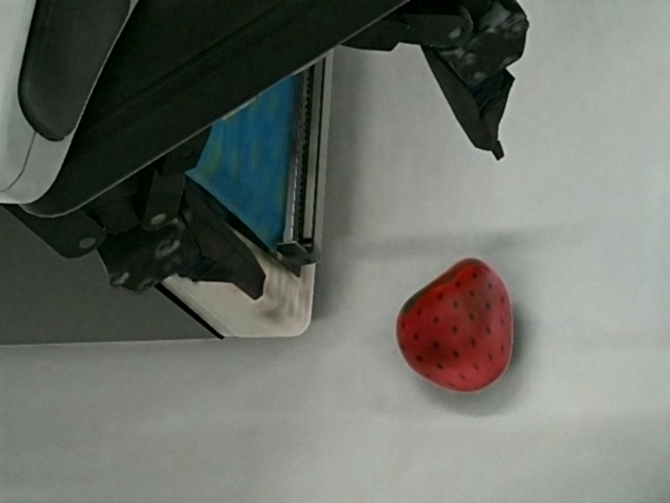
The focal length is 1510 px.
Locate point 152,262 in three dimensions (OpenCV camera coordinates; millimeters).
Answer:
(-51, 3, 419)

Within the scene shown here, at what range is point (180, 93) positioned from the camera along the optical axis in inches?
10.17

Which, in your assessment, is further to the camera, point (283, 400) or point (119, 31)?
point (283, 400)

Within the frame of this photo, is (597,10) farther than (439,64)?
Yes

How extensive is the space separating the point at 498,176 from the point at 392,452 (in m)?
0.120

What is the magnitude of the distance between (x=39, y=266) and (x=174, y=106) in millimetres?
283

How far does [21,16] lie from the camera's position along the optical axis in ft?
0.754

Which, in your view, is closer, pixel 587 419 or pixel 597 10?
pixel 587 419

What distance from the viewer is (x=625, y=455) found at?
0.558 m

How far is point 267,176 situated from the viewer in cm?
55.8

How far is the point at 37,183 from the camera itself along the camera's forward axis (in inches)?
9.57

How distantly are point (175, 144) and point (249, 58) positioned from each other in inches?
0.92

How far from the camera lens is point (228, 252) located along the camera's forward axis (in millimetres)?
441

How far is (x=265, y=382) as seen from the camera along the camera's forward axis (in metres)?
0.613

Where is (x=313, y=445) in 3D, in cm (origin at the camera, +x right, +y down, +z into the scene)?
(-0.8, 7.7, 59.7)

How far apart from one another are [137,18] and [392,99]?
38.6 centimetres

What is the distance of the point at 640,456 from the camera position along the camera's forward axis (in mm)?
556
